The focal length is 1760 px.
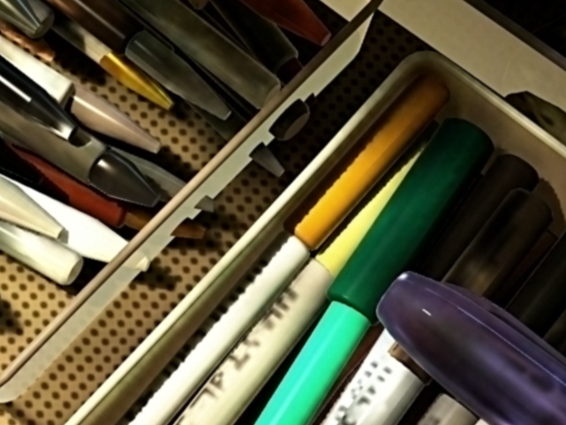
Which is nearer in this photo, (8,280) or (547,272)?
(547,272)

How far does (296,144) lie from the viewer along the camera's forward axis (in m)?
0.453

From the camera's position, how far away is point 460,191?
41.1 cm

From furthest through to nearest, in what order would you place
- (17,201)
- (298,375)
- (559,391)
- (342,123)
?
(342,123) → (17,201) → (298,375) → (559,391)

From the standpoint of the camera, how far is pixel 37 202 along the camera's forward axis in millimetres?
427

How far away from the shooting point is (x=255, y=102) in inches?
16.65

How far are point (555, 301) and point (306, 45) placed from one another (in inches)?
4.05

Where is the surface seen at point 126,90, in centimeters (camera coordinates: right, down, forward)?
(-4.1, -3.2, 45.9)

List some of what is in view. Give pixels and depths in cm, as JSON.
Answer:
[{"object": "green marker", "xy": [279, 420], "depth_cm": 39.5}, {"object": "grey pen", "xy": [115, 175], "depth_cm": 41.6}]

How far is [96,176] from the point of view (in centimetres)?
41.7

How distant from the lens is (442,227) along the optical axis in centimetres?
41.2

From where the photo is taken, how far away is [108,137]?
0.455 metres

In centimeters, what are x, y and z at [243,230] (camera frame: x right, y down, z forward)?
(-1.0, 0.4, 44.7)

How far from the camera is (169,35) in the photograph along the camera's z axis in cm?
42.9

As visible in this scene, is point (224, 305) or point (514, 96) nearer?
point (224, 305)

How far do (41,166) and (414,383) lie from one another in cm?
10.9

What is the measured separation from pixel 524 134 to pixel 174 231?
90 millimetres

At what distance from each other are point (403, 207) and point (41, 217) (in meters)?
0.087
